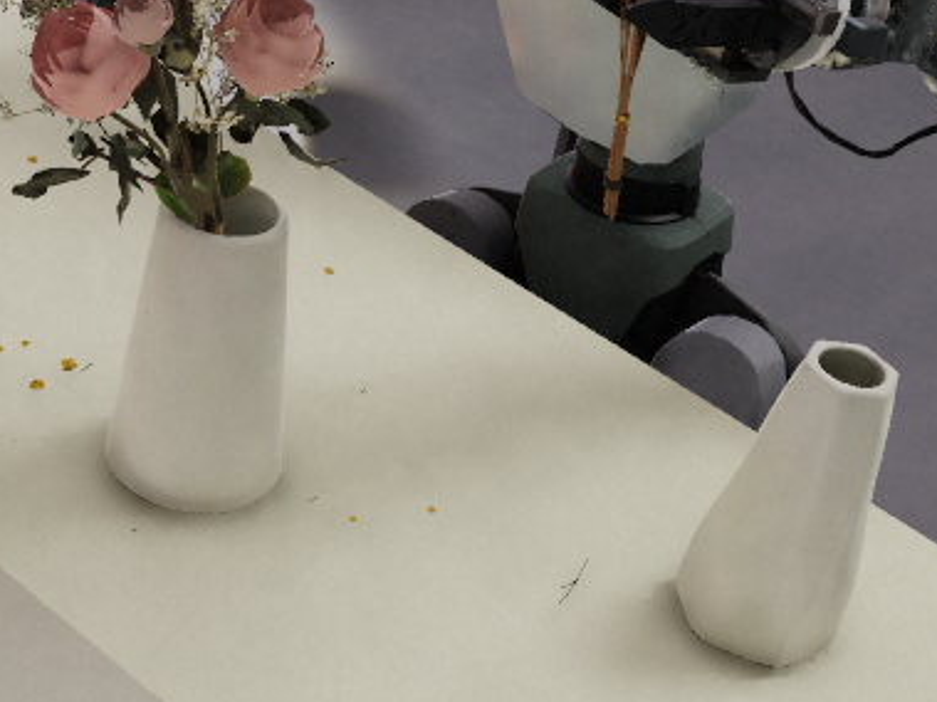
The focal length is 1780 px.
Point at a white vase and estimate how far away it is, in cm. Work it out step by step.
Pixel: (777, 574)
Edge pixels: (735, 657), (859, 346)
Apparent span = √((859 − 735)² + (657 − 346)²) = 335 px
True span ≈ 15.2 cm
Depth = focal length × true span ÷ apparent span = 1780 × 15.2 ÷ 335 = 80.8 cm
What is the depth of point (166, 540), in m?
0.805
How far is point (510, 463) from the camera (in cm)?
90.3
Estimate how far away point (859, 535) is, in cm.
80.3
